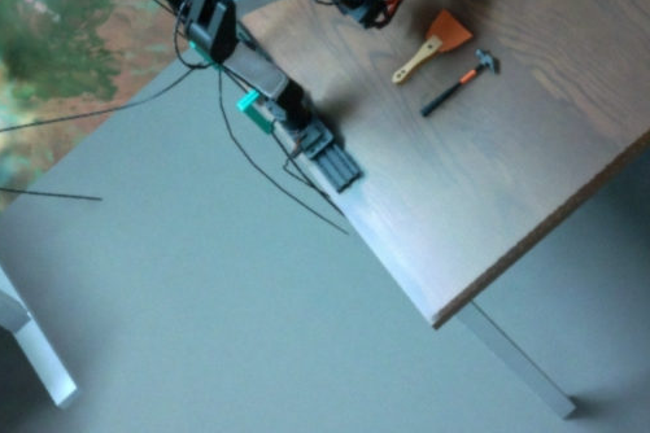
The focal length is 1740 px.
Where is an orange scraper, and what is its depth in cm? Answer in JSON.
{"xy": [452, 34], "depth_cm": 359.3}
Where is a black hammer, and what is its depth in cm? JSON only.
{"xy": [427, 109], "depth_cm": 353.3}
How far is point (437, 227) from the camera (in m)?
3.41
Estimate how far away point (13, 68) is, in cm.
465.6
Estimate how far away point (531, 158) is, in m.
3.39
